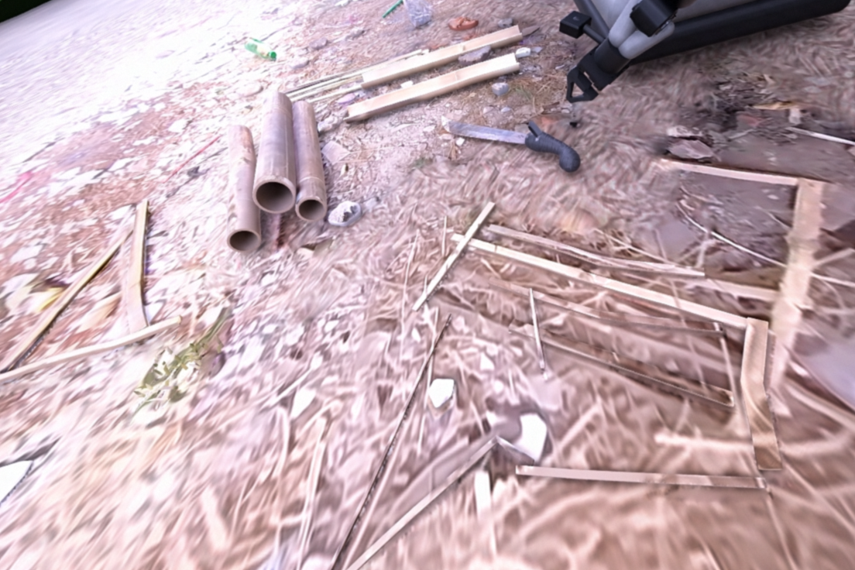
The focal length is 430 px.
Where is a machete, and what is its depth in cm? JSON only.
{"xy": [568, 156], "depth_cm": 82.5}
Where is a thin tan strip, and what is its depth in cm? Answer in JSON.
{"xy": [764, 453], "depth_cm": 46.2}
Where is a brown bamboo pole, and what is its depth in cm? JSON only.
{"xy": [240, 240], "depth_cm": 95.4}
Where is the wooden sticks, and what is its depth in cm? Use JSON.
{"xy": [136, 279], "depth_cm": 99.8}
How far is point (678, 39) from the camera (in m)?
0.92
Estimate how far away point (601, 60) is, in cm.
74.2
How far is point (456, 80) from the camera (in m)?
1.22
